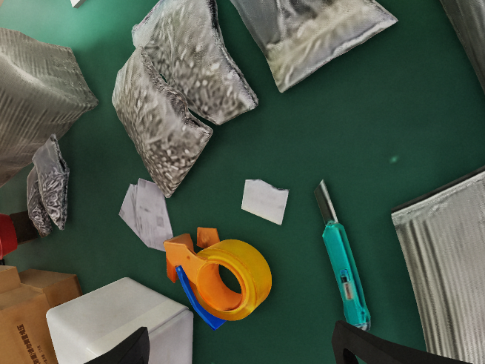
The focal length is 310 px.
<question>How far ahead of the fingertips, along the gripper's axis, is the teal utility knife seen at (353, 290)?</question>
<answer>6.7 inches</answer>
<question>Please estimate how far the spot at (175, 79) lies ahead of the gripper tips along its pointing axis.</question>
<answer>12.2 inches</answer>
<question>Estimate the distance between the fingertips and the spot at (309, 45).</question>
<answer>11.7 inches</answer>
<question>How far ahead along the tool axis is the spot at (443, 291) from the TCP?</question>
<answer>4.1 inches</answer>
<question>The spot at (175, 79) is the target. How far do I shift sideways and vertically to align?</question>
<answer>2.6 inches left / 5.5 inches up</answer>
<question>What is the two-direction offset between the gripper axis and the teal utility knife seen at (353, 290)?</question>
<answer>5.9 inches right / 3.9 inches down</answer>
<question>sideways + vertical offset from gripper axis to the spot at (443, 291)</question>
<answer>9.0 inches right / 2.9 inches down</answer>
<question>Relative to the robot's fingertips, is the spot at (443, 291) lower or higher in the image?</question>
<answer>higher</answer>
